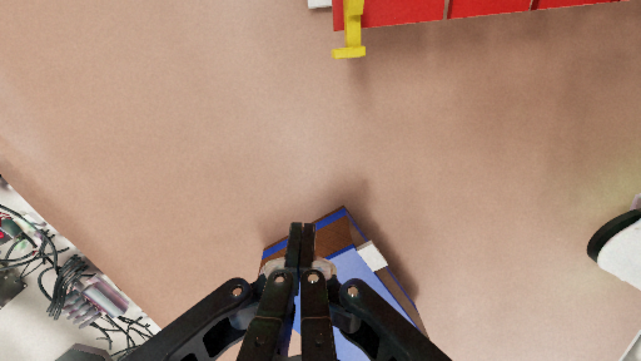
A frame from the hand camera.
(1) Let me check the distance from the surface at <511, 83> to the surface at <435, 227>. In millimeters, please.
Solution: 259 mm
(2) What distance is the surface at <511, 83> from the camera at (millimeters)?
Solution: About 336 mm.
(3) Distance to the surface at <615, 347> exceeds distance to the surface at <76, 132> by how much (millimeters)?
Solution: 377 mm.
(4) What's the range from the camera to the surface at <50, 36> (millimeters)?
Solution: It's about 284 mm away.
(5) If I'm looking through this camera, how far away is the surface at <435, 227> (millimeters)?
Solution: It's roughly 456 mm from the lens.
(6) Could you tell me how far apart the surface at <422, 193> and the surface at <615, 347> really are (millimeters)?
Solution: Around 894 mm.
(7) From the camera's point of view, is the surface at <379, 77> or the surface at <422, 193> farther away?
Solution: Farther: the surface at <422, 193>
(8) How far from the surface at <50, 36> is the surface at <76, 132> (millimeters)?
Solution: Around 117 mm, point to point.
